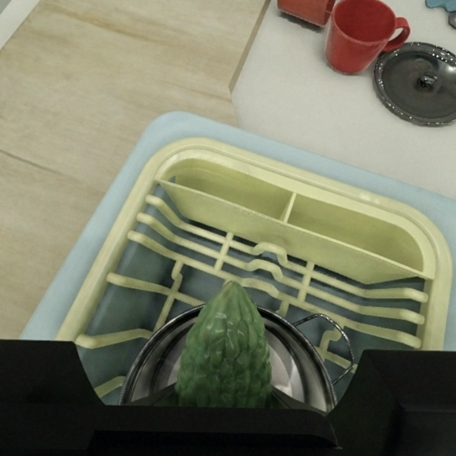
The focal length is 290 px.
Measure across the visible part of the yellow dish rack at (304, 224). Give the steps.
Physical size ≈ 14.5 cm
Edge pixels: (104, 242), (447, 244)
Apparent size = √((447 - 104)² + (244 - 242)²) = 343 px
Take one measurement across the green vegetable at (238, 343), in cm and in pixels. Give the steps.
Physical size ≈ 3.3 cm
Edge pixels: (185, 343), (268, 344)
Apparent size = √((268 - 185)² + (344 - 343)²) = 83 px
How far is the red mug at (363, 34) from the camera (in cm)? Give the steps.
Physical size ≈ 5.9 cm
Edge pixels: (340, 0), (377, 55)
Apparent size = √((377 - 340)² + (55 - 0)²) = 66 px
Distance = focal length · physical size / apparent size = 290 · 5.9 / 66 = 25.9 cm
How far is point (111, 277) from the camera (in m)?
0.118
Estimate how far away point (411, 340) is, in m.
0.113
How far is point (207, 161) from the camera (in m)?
0.135
